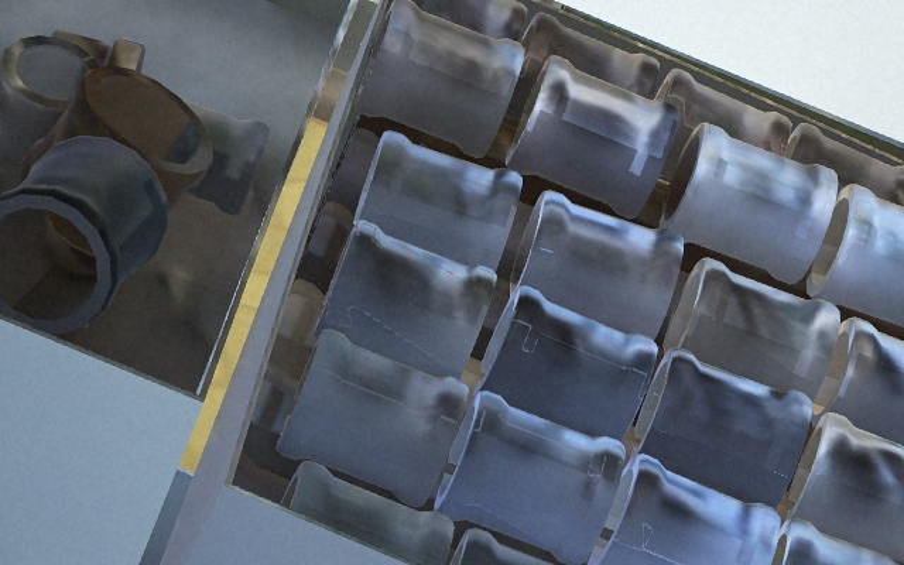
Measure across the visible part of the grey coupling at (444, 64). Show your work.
Actual size ≈ 3.1 cm
Endpoints: (419, 131), (460, 25)
Apparent size = √((460 − 419)² + (131 − 25)²) = 114 px
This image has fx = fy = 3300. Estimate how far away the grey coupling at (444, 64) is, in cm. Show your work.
Distance = focal length × actual size / apparent size = 3300 × 3.1 / 114 = 89.7 cm
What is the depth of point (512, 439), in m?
0.791
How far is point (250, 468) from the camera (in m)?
0.792
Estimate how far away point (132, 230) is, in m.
0.843
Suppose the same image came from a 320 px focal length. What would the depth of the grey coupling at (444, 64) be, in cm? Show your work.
Distance = focal length × actual size / apparent size = 320 × 3.1 / 114 = 8.7 cm
